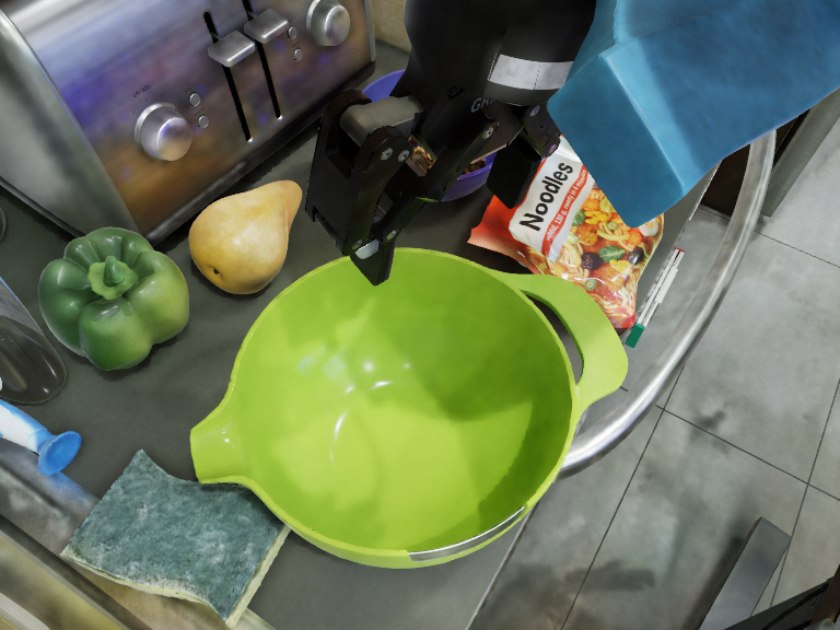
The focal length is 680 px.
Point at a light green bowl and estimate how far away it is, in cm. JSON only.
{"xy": [416, 401], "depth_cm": 46.0}
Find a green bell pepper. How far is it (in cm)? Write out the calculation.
Position in the image: (127, 311)
Edge pixels: (64, 249), (158, 343)
Apparent size = sqrt((158 - 64)^2 + (343 - 249)^2) = 133 px
Physical size ≈ 8.3 cm
Distance = focal length * physical size / apparent size = 680 * 8.3 / 133 = 42.4 cm
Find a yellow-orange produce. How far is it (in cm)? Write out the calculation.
Position in the image: (231, 234)
Edge pixels: (224, 290), (252, 189)
Apparent size = sqrt((252 - 224)^2 + (290 - 189)^2) = 105 px
Physical size ≈ 7.7 cm
Distance = focal length * physical size / apparent size = 680 * 7.7 / 105 = 49.9 cm
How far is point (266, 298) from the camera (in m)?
0.511
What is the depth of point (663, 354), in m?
0.587
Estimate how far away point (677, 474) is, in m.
1.344
